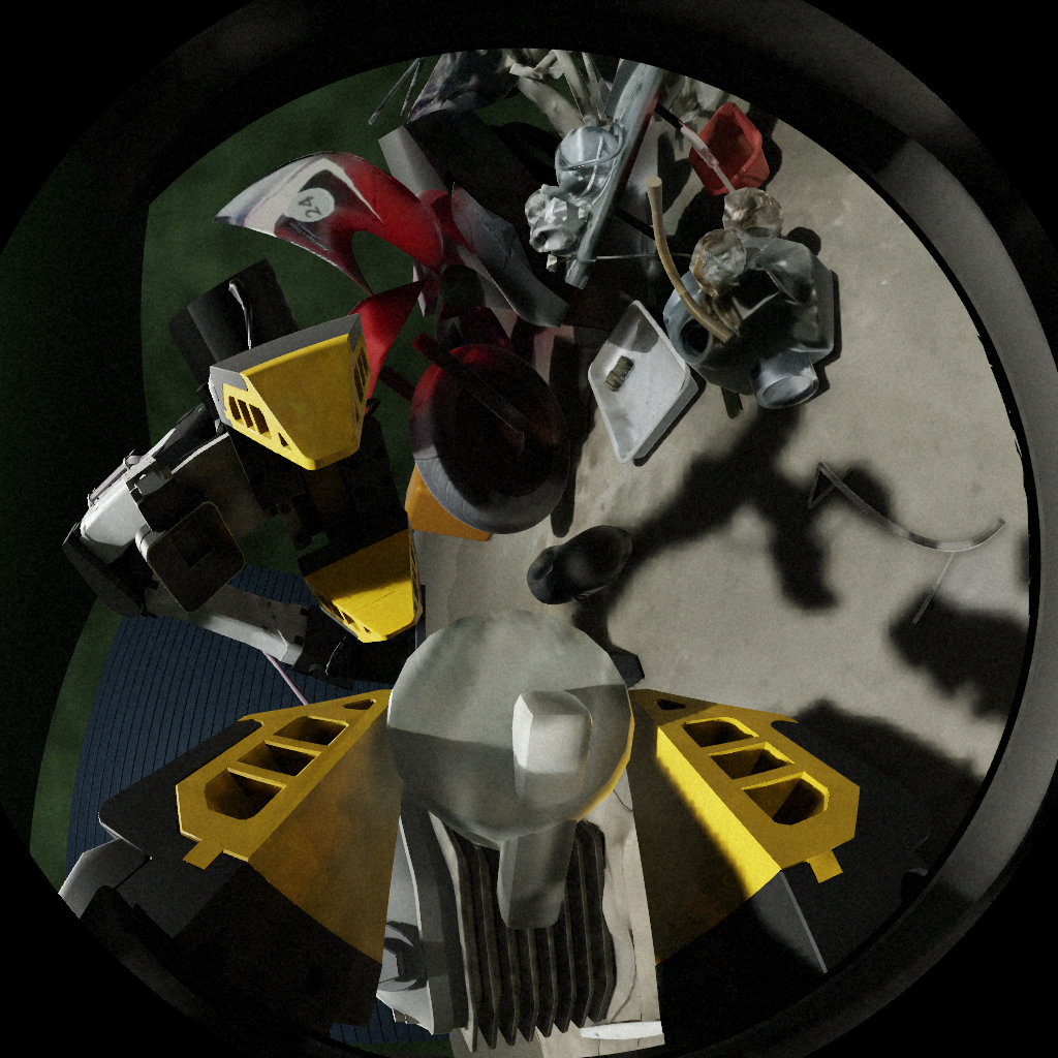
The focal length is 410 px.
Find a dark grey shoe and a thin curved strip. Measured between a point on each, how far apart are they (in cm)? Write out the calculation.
Dark grey shoe: pixel (577, 560), depth ≈ 75.8 cm
Thin curved strip: pixel (853, 498), depth ≈ 34.1 cm
Gap across the image ≈ 27.2 cm
Depth gap = 75.8 − 34.1 = 41.7 cm
Total distance = √(gap across the image² + depth gap²) = √(27.2² + 41.7²) = 49.8 cm
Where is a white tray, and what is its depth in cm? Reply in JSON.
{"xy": [657, 370], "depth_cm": 72.6}
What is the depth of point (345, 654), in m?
0.440
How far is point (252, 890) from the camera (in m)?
0.024
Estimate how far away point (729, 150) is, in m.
0.514
